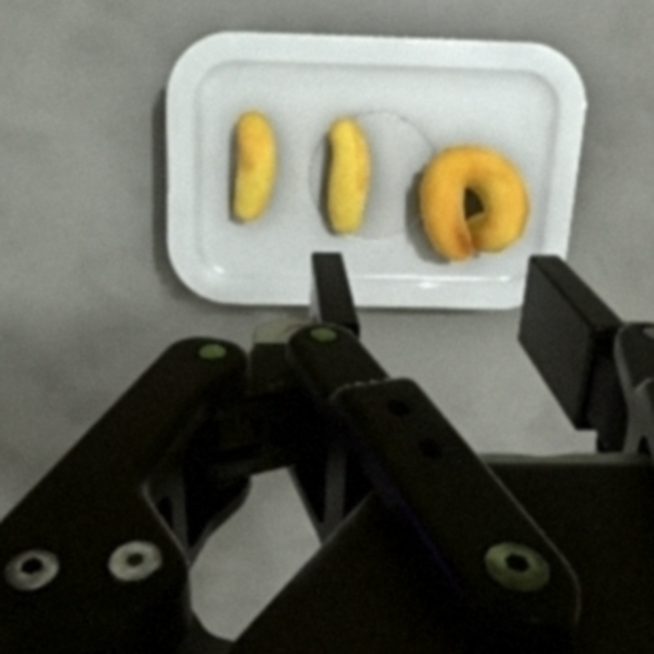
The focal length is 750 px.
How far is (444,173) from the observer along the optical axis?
0.892 feet

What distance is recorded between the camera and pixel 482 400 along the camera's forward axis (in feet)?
1.195

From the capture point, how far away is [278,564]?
0.388 m

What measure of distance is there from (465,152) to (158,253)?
0.139 meters

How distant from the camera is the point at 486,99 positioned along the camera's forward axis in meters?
0.282

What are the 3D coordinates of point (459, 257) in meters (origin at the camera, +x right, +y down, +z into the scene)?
(0.050, -0.028, 0.287)

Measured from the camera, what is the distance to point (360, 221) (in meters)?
0.287

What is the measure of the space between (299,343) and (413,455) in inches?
1.48

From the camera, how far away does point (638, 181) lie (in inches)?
13.06

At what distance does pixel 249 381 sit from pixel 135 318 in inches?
8.97

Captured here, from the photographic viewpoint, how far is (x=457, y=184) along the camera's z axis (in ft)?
0.894

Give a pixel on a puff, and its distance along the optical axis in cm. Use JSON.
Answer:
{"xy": [257, 129], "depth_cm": 26.4}

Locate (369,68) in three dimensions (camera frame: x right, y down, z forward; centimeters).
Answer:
(1.6, -9.8, 27.3)

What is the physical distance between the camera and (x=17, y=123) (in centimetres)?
30.0
